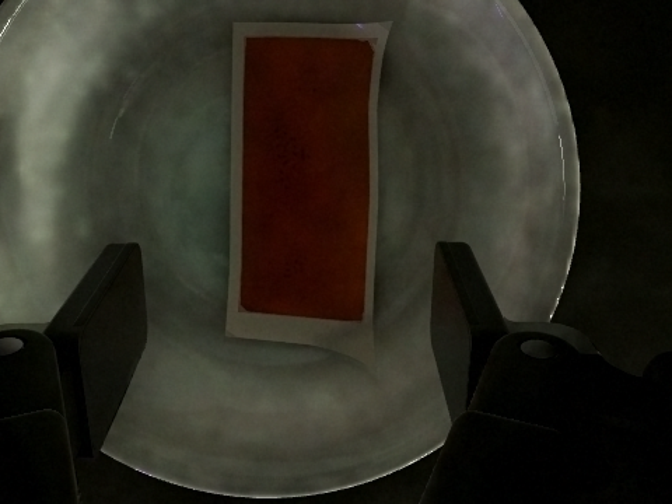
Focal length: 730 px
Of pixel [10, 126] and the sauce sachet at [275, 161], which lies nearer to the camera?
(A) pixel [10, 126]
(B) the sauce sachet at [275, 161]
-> A
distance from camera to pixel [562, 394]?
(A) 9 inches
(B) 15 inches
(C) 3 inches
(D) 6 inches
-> C
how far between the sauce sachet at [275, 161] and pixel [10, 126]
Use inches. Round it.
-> 2 inches.
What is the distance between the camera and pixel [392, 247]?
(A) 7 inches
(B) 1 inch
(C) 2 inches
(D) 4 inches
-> A
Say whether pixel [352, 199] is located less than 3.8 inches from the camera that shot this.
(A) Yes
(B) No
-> B
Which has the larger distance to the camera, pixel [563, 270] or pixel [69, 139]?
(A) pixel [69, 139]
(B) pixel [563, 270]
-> A
